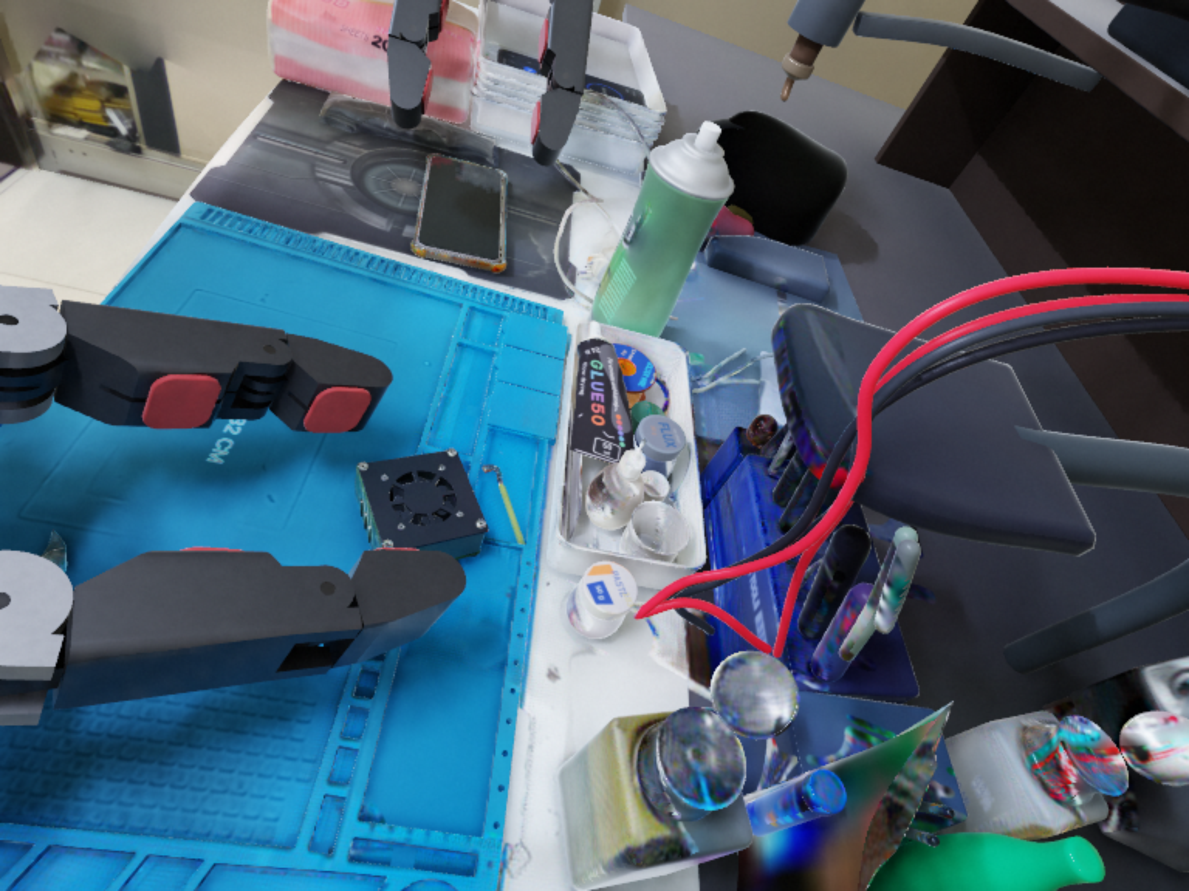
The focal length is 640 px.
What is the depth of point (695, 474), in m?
0.45
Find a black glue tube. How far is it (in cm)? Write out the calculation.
Location: (607, 436)
Opposite edges: (576, 392), (626, 396)
Size in the image = sqrt((626 - 576)^2 + (396 - 392)^2) = 50 px
True size ≈ 3.8 cm
Distance = focal length * true size / size in the image = 640 * 3.8 / 50 = 48.6 cm
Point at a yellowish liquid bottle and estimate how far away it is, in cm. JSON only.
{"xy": [664, 794], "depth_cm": 25.1}
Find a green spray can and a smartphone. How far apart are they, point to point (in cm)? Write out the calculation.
Green spray can: at (655, 223), depth ≈ 47.2 cm
Smartphone: at (459, 204), depth ≈ 61.1 cm
Offset in the image plane ≈ 18.7 cm
Depth offset = 61.1 - 47.2 = 13.9 cm
Straight-line distance = sqrt(offset in the image plane^2 + depth offset^2) = sqrt(18.7^2 + 13.9^2) = 23.3 cm
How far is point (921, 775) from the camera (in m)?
0.23
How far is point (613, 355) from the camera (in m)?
0.48
